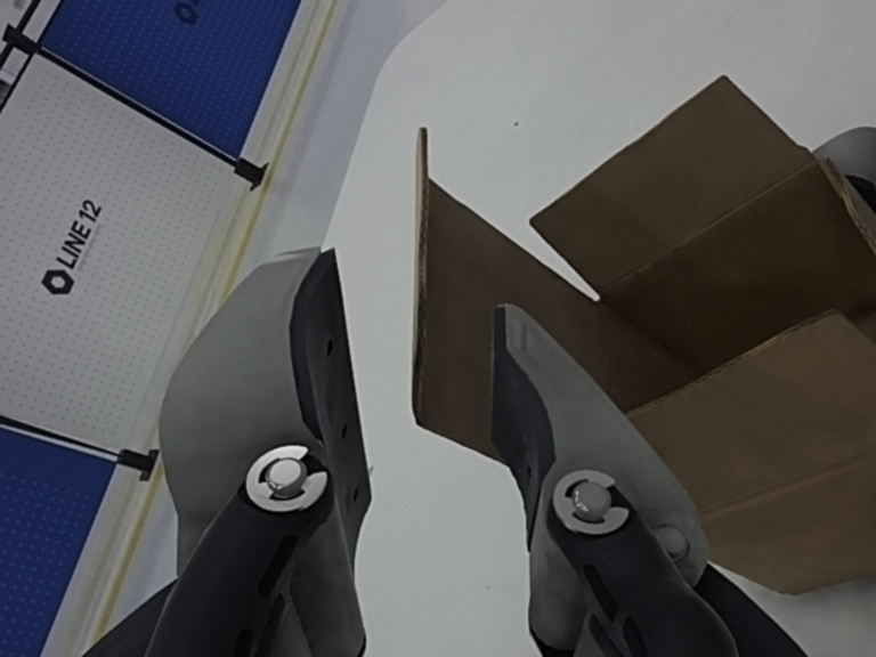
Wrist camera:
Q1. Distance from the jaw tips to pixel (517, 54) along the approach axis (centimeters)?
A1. 43 cm

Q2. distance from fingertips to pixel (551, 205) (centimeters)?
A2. 9 cm

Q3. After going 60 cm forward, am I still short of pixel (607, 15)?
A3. no

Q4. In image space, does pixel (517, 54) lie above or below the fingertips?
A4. above

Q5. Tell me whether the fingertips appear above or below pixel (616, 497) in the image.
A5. above

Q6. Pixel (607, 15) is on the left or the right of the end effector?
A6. right

